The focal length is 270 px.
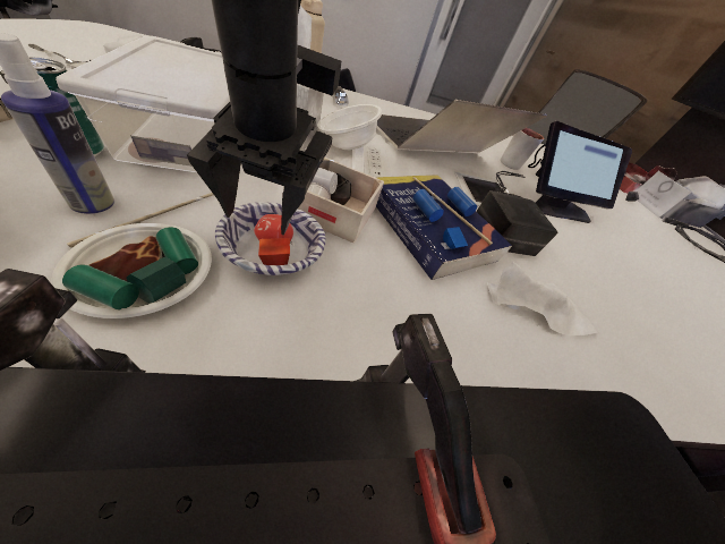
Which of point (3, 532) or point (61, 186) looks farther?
point (61, 186)

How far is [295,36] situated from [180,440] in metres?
0.266

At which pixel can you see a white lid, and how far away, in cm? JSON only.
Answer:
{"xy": [122, 71], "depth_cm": 43.1}

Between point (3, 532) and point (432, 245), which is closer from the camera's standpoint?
point (3, 532)

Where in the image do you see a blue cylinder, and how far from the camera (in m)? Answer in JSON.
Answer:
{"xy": [424, 204], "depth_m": 0.498}

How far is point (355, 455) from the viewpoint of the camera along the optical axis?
0.147 metres

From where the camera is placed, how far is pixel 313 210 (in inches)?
18.06

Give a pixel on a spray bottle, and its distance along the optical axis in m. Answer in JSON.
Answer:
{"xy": [36, 124], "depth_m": 0.293}

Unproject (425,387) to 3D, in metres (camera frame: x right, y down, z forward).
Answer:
(0.033, 0.060, 0.144)

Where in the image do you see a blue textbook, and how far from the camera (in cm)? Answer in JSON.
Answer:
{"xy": [450, 263], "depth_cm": 45.3}

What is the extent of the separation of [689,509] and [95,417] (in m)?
0.345

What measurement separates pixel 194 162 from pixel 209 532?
0.902 feet

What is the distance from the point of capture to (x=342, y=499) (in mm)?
122

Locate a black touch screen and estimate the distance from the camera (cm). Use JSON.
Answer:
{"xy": [586, 166], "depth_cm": 72.9}

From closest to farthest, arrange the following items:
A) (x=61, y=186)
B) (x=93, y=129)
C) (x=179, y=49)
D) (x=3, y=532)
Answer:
(x=3, y=532) → (x=61, y=186) → (x=93, y=129) → (x=179, y=49)

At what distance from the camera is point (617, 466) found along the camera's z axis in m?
0.180

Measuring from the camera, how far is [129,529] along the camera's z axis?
0.101 metres

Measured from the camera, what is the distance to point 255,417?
146 mm

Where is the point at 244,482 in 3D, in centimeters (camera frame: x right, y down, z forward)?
(-5.1, 9.0, 11.8)

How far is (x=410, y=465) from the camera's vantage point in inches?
5.43

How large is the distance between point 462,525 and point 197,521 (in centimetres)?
10.8

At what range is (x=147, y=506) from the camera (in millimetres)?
106

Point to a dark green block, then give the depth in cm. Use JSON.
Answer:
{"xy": [155, 275], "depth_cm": 30.1}
